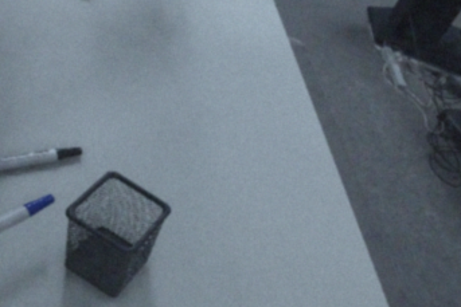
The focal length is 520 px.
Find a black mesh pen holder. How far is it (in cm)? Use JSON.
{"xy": [104, 240], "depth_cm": 47.8}
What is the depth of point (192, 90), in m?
0.817
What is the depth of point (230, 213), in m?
0.674
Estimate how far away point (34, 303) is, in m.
0.518
